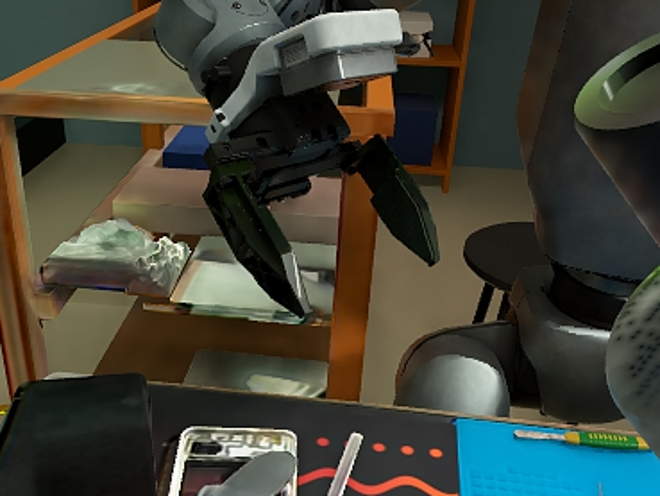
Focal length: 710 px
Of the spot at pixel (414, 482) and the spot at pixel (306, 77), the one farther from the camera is the spot at pixel (414, 482).
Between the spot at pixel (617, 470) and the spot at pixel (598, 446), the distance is 1.9 cm.
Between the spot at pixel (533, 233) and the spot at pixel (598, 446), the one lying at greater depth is the spot at pixel (533, 233).
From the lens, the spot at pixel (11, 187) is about 77.2 cm away.
